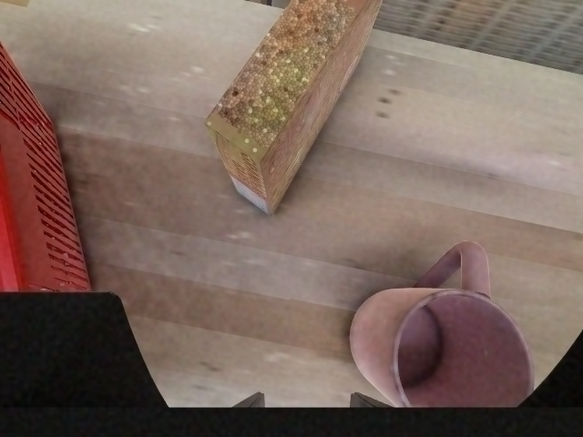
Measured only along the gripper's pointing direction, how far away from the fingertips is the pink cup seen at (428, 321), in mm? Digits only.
136

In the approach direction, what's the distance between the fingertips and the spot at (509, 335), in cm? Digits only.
6.4

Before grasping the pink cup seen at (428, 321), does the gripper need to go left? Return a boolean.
false

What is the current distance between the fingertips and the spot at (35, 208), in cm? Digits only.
18.2

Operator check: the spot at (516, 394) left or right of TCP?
right

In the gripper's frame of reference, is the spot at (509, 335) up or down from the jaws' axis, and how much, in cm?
down 2.5

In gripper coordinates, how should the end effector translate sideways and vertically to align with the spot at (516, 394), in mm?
right 114 / down 49

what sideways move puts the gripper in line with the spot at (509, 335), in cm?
right 11.4

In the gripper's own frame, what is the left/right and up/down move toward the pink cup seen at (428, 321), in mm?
right 102 / down 74

